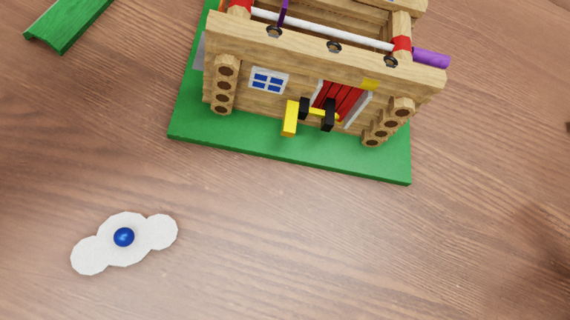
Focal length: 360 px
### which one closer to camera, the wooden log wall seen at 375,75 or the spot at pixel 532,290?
the wooden log wall seen at 375,75

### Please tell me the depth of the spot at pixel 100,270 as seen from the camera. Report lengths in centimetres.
approximately 28.2 centimeters

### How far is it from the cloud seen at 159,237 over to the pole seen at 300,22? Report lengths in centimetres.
approximately 22.6 centimeters

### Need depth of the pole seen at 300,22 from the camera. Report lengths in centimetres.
approximately 32.9 centimeters

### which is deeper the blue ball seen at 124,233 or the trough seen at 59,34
the trough

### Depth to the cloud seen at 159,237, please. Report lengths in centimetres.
approximately 30.1 centimeters

